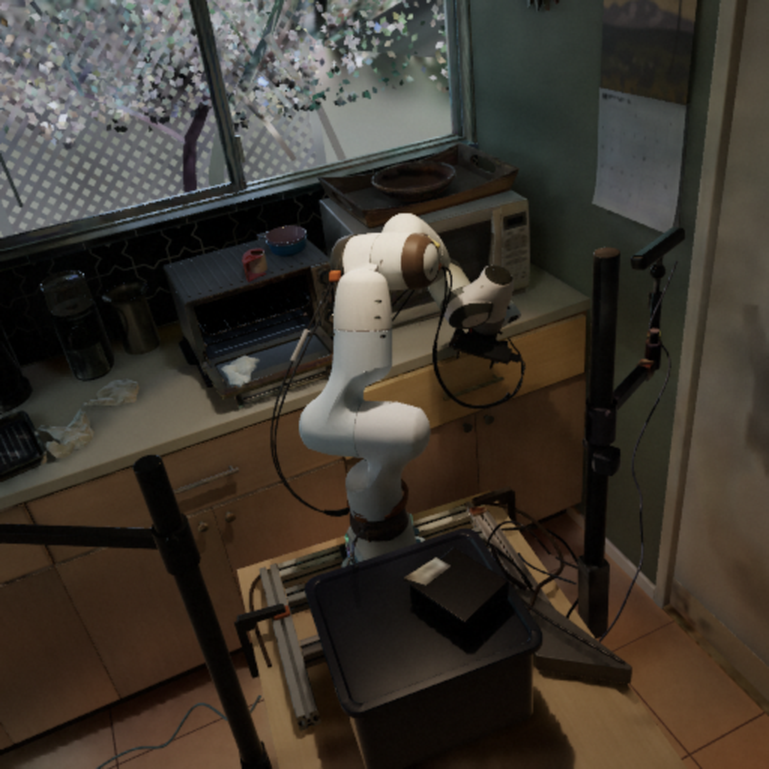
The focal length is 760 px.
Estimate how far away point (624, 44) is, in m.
1.784
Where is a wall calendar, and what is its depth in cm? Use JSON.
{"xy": [642, 144], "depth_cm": 183.2}
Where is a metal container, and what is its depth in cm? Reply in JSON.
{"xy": [128, 316], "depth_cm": 222.2}
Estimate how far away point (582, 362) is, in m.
2.358
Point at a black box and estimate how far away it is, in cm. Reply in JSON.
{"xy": [454, 598], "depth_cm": 125.1}
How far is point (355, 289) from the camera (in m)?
1.361
